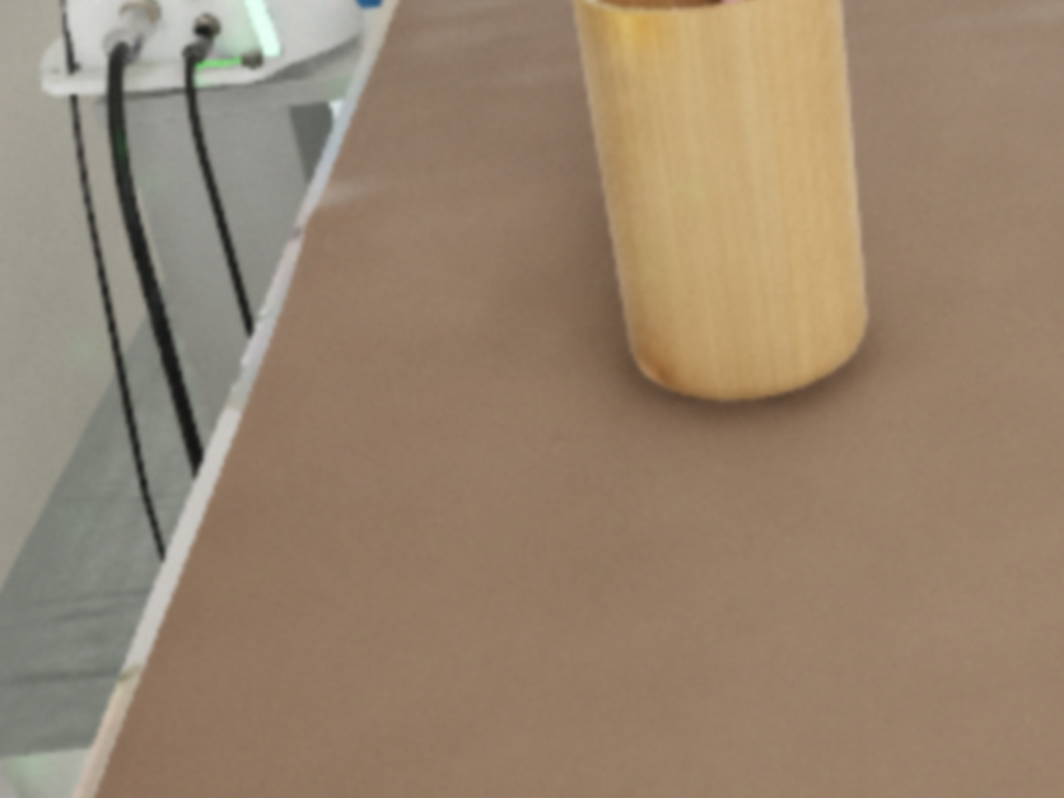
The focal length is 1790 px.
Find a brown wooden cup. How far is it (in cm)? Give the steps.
Position in the image: (764, 78)
Endpoints: (602, 178), (853, 142)
Span in pixels = √((853 - 602)² + (178 - 142)²) = 254 px
Physical span ≈ 7.7 cm
Distance from the camera = focal length × physical span / span in pixels = 1790 × 7.7 / 254 = 54.3 cm
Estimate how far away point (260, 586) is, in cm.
50.4
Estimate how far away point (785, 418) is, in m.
0.549
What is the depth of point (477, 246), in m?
0.682
